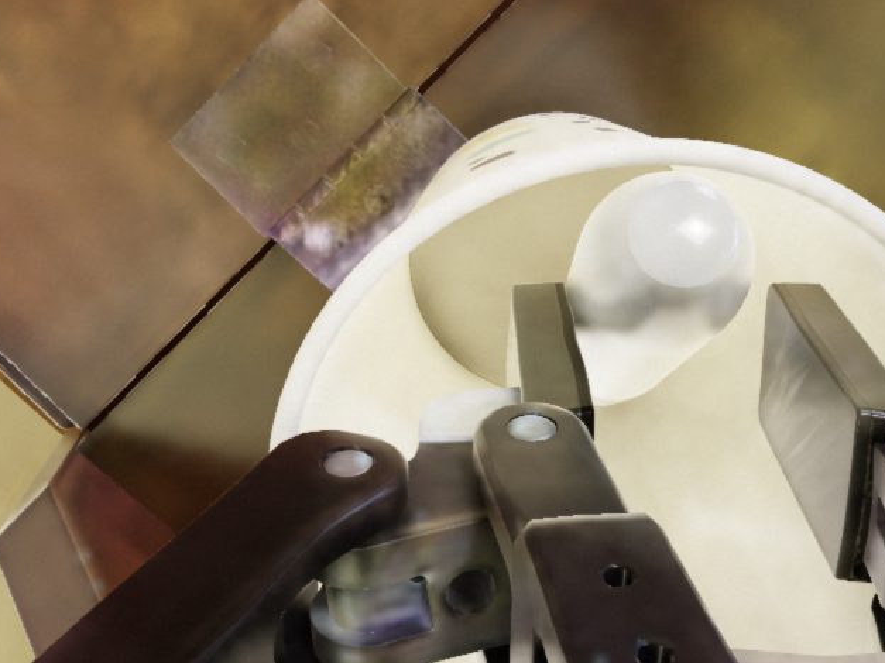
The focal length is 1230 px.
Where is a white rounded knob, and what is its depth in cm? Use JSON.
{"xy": [669, 258], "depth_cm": 12.3}
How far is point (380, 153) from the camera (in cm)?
24.9
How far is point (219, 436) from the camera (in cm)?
26.5
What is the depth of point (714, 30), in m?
0.24
